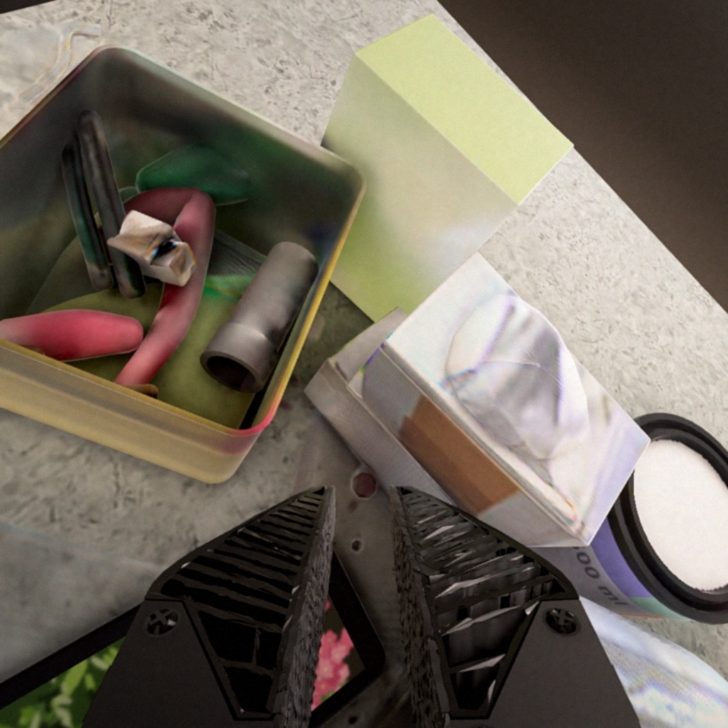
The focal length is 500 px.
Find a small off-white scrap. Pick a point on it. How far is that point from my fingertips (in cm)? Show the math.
Where the fingertips would meet: pixel (362, 499), depth ≈ 13.2 cm
Small off-white scrap: pixel (173, 255), depth ≈ 19.4 cm
Forward = object depth − fingertip depth = 19.4 − 13.2 = 6.2 cm
Right of the fingertips ≈ -7.3 cm
Down from the fingertips ≈ -7.7 cm
Straight-line distance = √(forward² + right² + down²) = √(6.2² + (-7.3)² + (-7.7)²) = 12.3 cm
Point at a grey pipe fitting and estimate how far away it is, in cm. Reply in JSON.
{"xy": [243, 364], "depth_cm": 19.6}
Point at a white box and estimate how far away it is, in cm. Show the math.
Position in the image: (489, 427)
Opposite edges: (408, 316), (605, 517)
Size in pixels = √((605 − 408)² + (517 − 316)²) = 281 px
Physical size ≈ 10.0 cm
Depth = focal length × physical size ÷ size in pixels = 500 × 10.0 ÷ 281 = 17.8 cm
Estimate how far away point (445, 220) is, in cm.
22.4
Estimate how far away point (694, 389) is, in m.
0.39
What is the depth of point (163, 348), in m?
0.20
